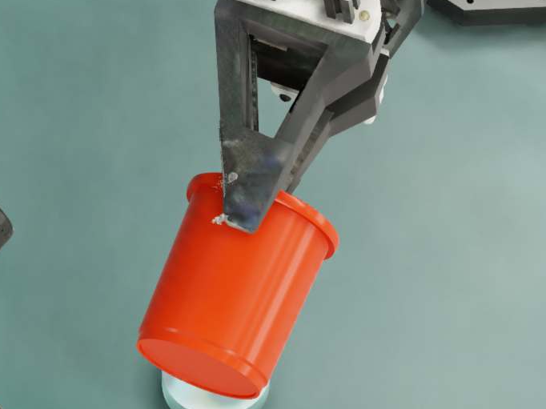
Compared with the spot at (202, 281), the spot at (455, 129) is farther from the lens by 340mm.
Measured point to point, the red cup at pixel (207, 323) and the spot at (202, 281) are 17mm apart.
Between the red cup at pixel (207, 323) and the spot at (487, 4), the one lying at greater depth is the spot at (487, 4).
The spot at (415, 135) lies at roughly 1163mm from the camera.
The spot at (157, 164) has a depth from the camera of 1146mm.
The depth of the spot at (119, 344) is 1085mm.
The spot at (237, 349) appears at a camera distance of 820mm.
